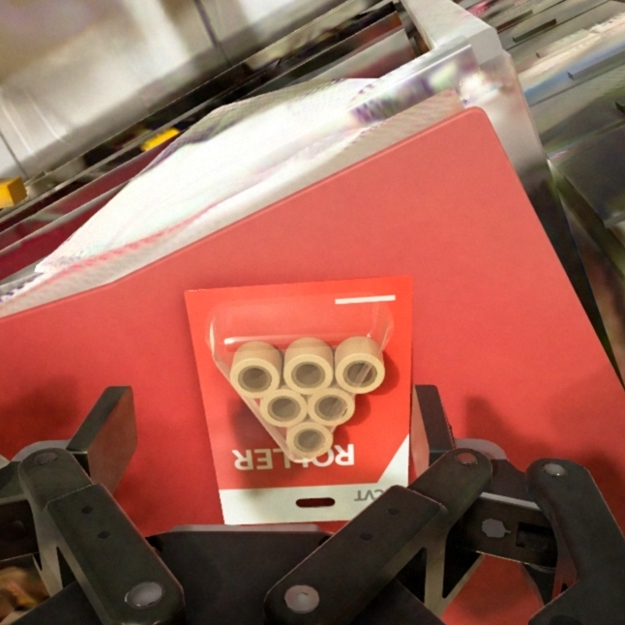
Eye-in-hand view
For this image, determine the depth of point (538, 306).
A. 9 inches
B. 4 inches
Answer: A.
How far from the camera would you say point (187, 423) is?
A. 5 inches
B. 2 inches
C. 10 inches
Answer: C.
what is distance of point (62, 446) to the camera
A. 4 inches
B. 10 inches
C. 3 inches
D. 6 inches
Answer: D.
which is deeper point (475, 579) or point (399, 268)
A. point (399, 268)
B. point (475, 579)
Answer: B.
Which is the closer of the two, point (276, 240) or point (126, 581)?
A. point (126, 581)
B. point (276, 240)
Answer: A.
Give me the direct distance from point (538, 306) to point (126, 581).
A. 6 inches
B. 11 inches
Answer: A.
